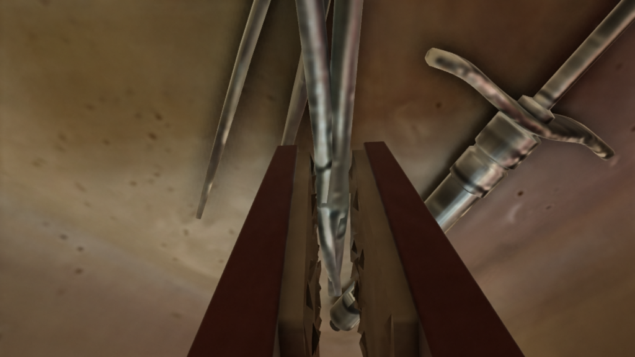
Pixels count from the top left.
> Report the distance the silver tweezers seen at [241, 62] lies ahead of the fingertips along the gripper's heading. Tell me briefly.
2.0 cm in the pointing direction.
> Figure out the three-component gripper-frame offset to the silver metal syringe. Answer in a sentence.
Shift 4.5 cm to the right, 0.5 cm up and 2.9 cm forward.
> Which horizontal and vertical shift centers the end effector on the silver tweezers seen at [241, 62]? Tell me briefly.
1.8 cm to the left and 2.2 cm up.
